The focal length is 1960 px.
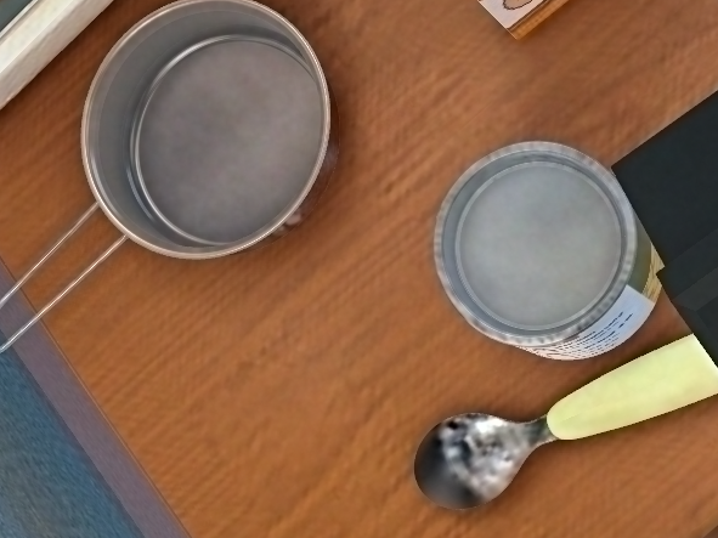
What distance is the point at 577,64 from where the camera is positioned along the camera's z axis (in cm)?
69.2

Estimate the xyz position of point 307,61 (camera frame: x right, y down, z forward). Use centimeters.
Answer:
(-1.8, -7.4, 69.4)

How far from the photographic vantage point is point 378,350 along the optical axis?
70.1 centimetres

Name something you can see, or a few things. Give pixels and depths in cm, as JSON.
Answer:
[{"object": "spoon", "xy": [473, 447], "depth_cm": 67.0}, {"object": "saucepan", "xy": [235, 101], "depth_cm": 73.1}]

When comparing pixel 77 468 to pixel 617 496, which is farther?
pixel 77 468

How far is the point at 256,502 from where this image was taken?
70.8 centimetres

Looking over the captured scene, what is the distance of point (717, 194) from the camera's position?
13.83 inches

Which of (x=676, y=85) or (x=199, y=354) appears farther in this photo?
(x=199, y=354)

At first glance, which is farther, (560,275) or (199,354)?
(199,354)

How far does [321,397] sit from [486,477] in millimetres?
72

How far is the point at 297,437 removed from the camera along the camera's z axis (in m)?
0.706

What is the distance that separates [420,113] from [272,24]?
62mm

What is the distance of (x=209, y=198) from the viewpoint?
0.729m

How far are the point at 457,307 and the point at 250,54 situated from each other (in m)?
0.152

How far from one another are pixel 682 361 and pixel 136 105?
0.232 metres

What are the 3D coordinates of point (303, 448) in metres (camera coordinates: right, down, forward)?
(-0.020, 0.064, 0.705)

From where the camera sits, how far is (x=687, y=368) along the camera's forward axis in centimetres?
64.8

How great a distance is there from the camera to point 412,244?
2.304 ft
